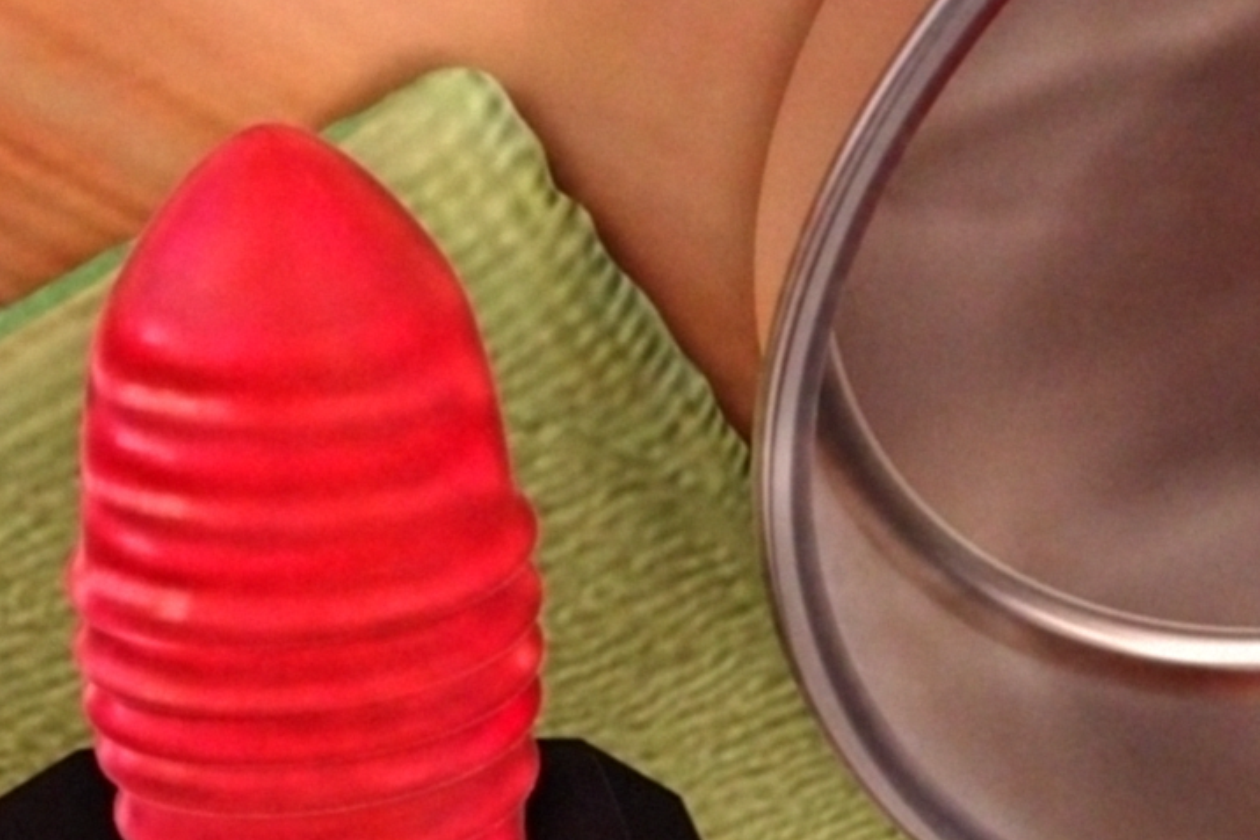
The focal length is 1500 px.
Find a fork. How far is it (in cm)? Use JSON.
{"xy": [285, 501], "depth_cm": 7.0}
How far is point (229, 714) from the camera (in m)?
0.072
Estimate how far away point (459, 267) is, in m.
0.102
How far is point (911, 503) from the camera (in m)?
0.118
